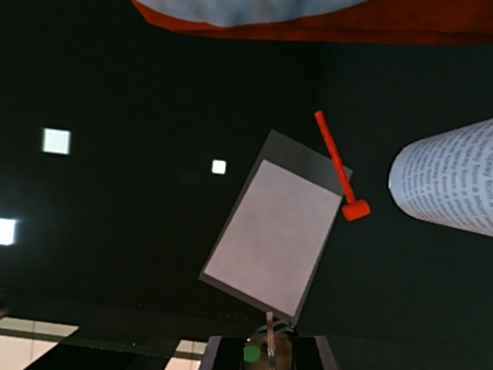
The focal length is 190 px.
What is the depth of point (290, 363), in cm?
7.8
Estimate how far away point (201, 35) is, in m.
0.115
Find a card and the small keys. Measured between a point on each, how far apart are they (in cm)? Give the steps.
Card: pixel (289, 188), depth ≈ 11.6 cm
Small keys: pixel (277, 335), depth ≈ 7.6 cm
Difference in the image plane ≈ 6.0 cm
Depth difference = 11.6 - 7.6 = 4.0 cm
Total distance = √(difference in the image plane² + depth difference²) = √(6.0² + 4.0²) = 7.2 cm
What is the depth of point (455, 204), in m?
0.077
